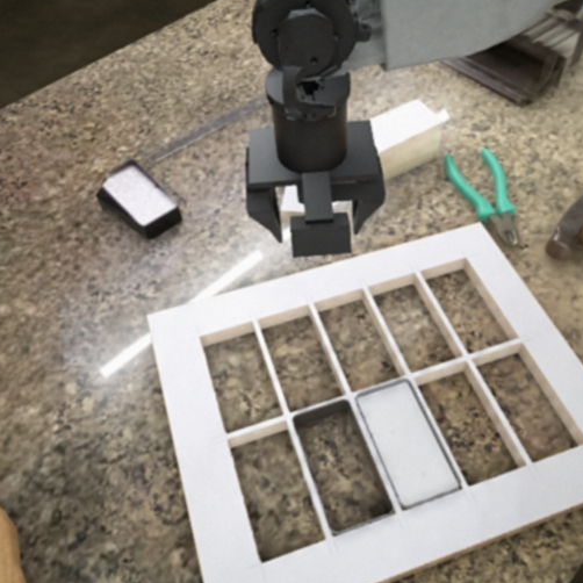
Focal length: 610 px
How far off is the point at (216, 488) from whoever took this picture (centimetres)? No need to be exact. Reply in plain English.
Roughly 49 centimeters from the viewpoint.
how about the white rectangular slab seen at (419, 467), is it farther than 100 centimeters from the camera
nope
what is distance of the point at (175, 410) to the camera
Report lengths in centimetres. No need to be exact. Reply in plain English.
54 centimeters from the camera.
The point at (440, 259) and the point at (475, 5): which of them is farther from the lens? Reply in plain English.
The point at (440, 259), it's more distant.
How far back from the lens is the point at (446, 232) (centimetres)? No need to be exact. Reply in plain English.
About 64 centimeters.
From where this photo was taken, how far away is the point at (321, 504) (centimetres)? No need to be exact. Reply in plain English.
The point at (321, 504) sits about 48 centimeters away.
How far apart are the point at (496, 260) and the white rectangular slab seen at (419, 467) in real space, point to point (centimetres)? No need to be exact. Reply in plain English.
Around 24 centimeters.
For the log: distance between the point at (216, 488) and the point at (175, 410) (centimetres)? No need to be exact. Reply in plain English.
8 centimeters
